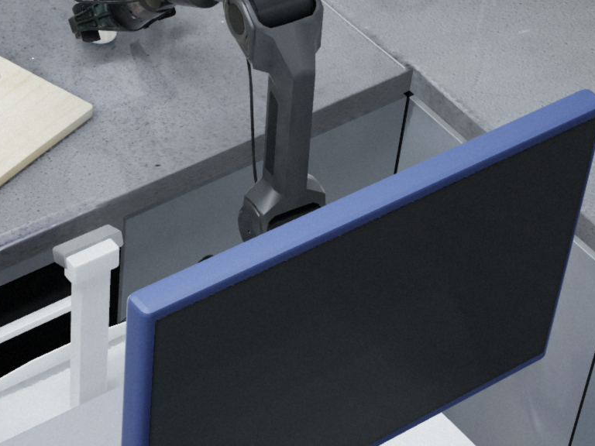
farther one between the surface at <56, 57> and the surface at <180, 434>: surface at <56, 57>
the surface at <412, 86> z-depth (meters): 2.76
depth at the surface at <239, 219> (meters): 2.44
